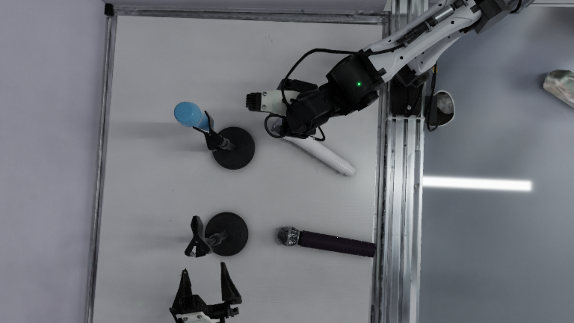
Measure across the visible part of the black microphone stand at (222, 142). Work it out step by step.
Actual size ≈ 9.2 cm
Edge pixels: (213, 155), (234, 126)
Apparent size = √((234 - 213)² + (155 - 126)²) = 36 px
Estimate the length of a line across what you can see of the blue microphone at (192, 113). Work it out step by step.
Actual size ≈ 4.5 cm
Edge pixels: (190, 127), (194, 104)
Apparent size = √((194 - 190)² + (127 - 104)²) = 23 px
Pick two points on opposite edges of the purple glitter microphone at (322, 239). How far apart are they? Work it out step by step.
Actual size ≈ 23.9 cm
Edge pixels: (278, 234), (375, 247)
Apparent size = √((375 - 278)² + (247 - 234)²) = 98 px
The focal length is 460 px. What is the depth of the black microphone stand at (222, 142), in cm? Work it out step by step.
Depth = focal length × actual size / apparent size = 460 × 9.2 / 36 = 117.6 cm
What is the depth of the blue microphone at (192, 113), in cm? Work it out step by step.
Depth = focal length × actual size / apparent size = 460 × 4.5 / 23 = 90.0 cm
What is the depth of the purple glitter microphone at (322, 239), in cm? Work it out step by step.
Depth = focal length × actual size / apparent size = 460 × 23.9 / 98 = 112.2 cm
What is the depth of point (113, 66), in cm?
124.0
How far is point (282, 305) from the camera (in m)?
1.150
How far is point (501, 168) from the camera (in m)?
1.136
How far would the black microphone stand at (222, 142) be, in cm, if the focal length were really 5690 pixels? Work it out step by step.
Depth = focal length × actual size / apparent size = 5690 × 9.2 / 36 = 1454.1 cm
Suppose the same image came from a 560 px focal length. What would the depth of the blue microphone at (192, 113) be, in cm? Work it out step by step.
Depth = focal length × actual size / apparent size = 560 × 4.5 / 23 = 109.6 cm
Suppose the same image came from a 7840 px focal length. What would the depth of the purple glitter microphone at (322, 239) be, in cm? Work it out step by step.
Depth = focal length × actual size / apparent size = 7840 × 23.9 / 98 = 1912.0 cm
